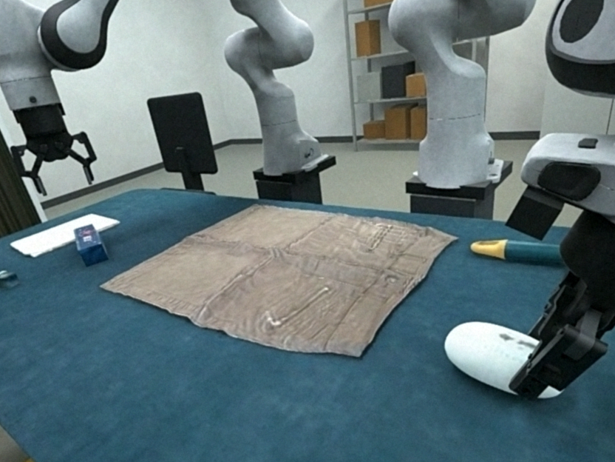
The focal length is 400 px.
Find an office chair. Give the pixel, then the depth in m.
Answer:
(181,121), 1.960 m

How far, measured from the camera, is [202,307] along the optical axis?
561mm

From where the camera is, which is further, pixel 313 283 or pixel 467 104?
pixel 467 104

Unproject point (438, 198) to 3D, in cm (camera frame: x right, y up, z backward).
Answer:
(28.3, 6.8, -89.5)

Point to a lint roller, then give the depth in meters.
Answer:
[540,253], 0.577 meters

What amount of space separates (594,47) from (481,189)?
60.4cm

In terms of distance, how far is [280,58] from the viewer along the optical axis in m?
1.061

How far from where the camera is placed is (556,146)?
0.948ft

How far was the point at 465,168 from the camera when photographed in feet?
2.827

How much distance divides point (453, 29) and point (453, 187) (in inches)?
11.75

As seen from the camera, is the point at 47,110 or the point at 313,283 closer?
the point at 313,283

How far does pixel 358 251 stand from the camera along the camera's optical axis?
0.684 meters

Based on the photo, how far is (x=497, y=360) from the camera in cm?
36.7

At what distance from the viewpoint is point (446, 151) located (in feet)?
2.826

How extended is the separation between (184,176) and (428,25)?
156.7 cm

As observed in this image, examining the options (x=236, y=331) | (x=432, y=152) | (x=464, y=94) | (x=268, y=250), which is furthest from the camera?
(x=432, y=152)

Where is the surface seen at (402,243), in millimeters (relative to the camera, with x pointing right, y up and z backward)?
(160, -23, -689)

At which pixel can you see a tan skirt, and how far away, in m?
(233, 266), 0.687 m

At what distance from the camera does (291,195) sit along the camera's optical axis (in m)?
1.163

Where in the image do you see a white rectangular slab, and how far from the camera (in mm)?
(50,240), 937 mm

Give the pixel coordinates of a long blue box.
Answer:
(94, 249)

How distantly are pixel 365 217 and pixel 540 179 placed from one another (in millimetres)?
546
